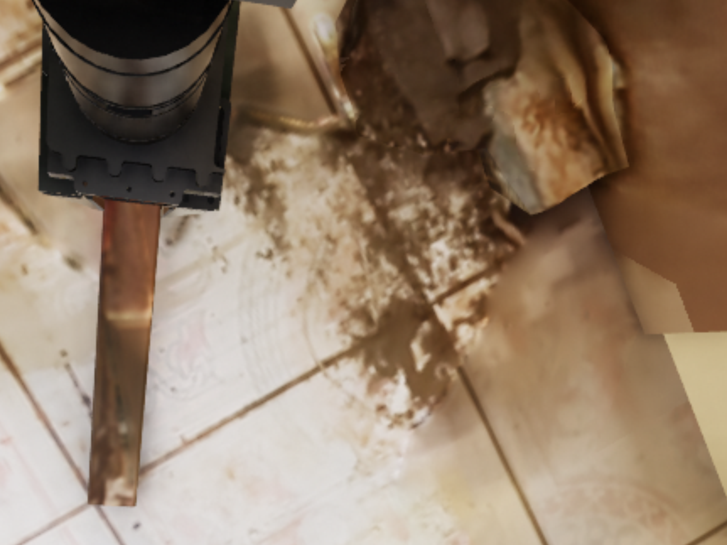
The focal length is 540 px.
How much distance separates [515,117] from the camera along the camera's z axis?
47.0cm

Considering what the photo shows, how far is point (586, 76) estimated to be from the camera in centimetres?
47.8

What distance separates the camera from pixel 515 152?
475mm

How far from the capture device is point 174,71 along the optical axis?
0.162 metres

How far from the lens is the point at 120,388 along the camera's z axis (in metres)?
0.321

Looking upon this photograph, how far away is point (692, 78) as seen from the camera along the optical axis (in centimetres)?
44.9

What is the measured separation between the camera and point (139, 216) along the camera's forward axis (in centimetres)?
32.0

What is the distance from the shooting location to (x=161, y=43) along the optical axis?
0.477ft

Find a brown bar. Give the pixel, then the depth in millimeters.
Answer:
(112, 453), 320 millimeters
